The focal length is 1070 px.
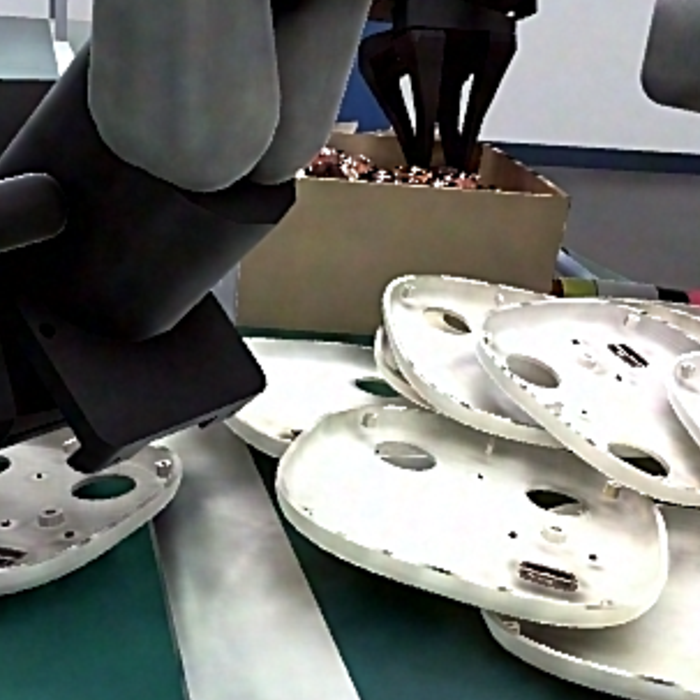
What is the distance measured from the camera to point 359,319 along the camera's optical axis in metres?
0.517

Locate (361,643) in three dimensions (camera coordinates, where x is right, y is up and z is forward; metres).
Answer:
(0.003, -0.074, 0.264)

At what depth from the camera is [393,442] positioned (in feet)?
1.130

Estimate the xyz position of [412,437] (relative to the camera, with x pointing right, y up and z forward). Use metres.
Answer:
(0.020, -0.029, 0.350)

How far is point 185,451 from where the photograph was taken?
36.3cm

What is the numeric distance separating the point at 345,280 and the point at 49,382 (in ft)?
0.954

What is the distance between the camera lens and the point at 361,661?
256 mm

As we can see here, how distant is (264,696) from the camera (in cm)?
23.7

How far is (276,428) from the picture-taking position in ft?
1.173

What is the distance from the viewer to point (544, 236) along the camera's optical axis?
0.514 m

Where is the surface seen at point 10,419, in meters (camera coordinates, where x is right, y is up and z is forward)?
(-0.077, -0.016, 0.237)

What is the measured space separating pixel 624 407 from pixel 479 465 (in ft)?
0.189

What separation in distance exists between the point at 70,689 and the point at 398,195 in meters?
0.312

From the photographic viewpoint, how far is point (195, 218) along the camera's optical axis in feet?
0.721

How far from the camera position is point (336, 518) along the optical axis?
28.4cm
